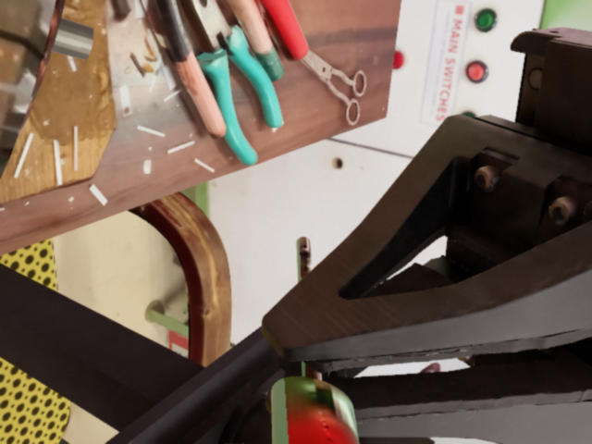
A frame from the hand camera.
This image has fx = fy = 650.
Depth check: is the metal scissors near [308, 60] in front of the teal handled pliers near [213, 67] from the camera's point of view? No
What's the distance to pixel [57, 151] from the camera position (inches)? 13.2 inches
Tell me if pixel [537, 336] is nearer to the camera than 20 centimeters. Yes
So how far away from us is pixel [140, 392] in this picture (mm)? 510 millimeters
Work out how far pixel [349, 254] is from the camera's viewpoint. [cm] 13.3 centimeters
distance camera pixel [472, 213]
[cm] 15.2 centimeters
